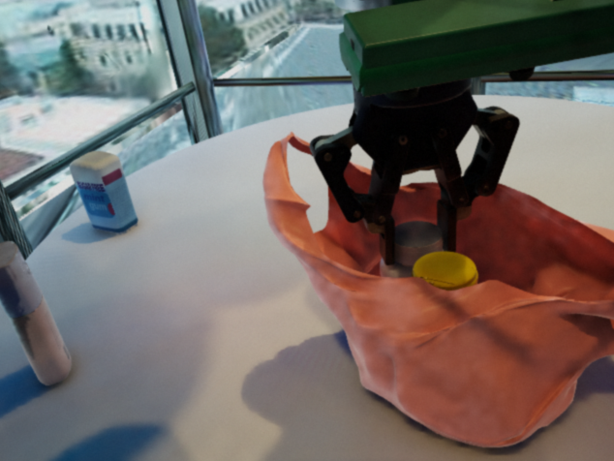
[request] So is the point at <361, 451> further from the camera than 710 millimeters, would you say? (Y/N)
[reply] N
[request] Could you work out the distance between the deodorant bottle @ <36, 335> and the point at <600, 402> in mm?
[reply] 424
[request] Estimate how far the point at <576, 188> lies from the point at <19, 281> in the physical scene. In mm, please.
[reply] 585
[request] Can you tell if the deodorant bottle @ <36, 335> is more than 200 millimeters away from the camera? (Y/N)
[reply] Y
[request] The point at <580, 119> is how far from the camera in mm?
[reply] 812
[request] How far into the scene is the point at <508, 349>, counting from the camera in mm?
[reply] 310
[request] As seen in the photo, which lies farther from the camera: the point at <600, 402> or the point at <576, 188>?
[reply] point at <576, 188>
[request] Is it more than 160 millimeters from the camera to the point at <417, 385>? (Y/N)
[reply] Y
